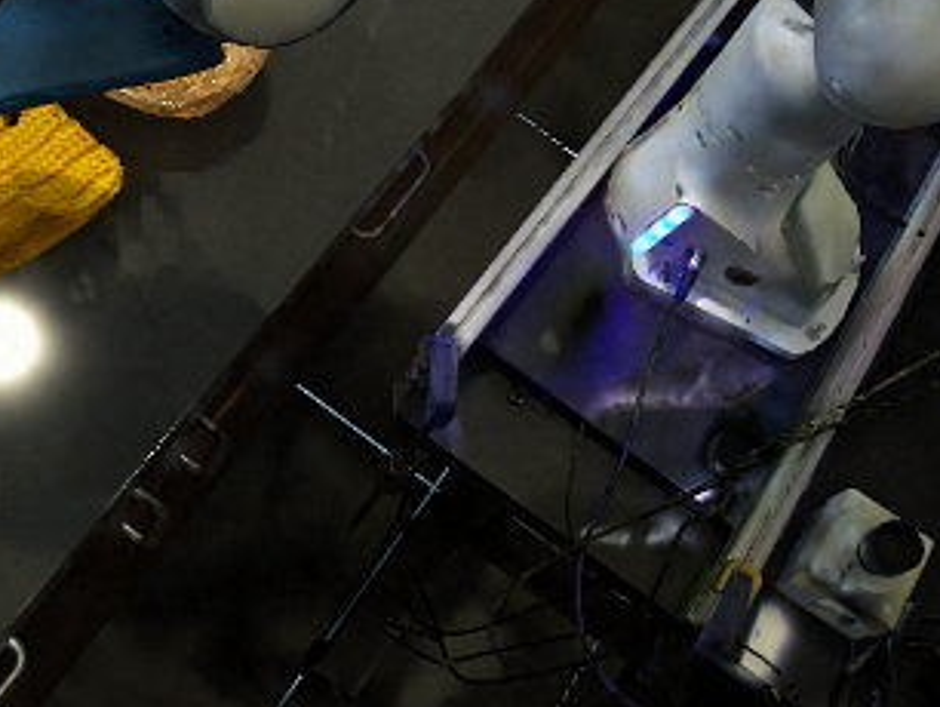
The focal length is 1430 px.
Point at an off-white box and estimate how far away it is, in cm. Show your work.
Location: (880, 567)
Endpoints: (822, 617), (891, 513)
Size in the image = √((891 - 822)² + (617 - 513)²) = 125 px
Real size ≈ 9.3 cm
Depth = focal length · real size / size in the image = 1430 · 9.3 / 125 = 106.4 cm
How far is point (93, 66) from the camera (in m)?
0.712
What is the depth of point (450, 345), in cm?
104.0
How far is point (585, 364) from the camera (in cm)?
110.2
